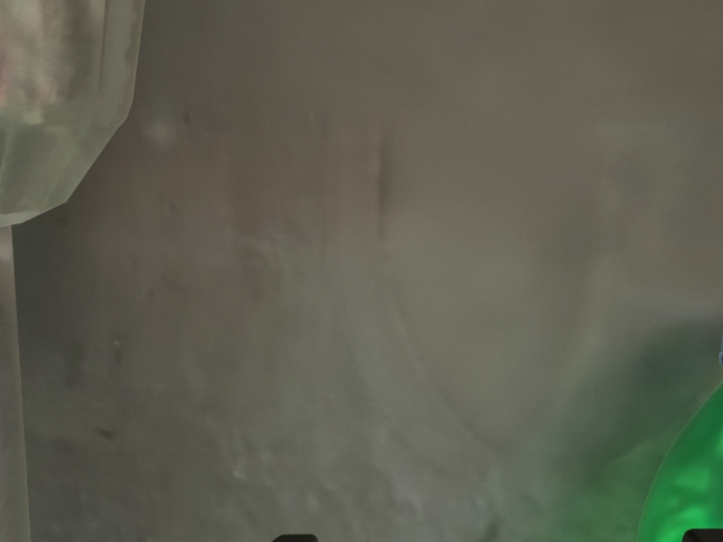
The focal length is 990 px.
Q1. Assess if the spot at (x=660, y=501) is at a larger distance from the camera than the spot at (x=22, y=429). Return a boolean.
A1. true

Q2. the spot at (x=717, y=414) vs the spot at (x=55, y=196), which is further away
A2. the spot at (x=717, y=414)

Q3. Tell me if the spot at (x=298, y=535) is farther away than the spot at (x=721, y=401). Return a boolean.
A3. false

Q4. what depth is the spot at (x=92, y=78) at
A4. 12.2 centimetres

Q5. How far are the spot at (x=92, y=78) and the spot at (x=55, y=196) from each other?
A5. 1.8 centimetres

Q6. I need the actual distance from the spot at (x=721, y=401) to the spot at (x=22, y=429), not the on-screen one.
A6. 29.2 centimetres

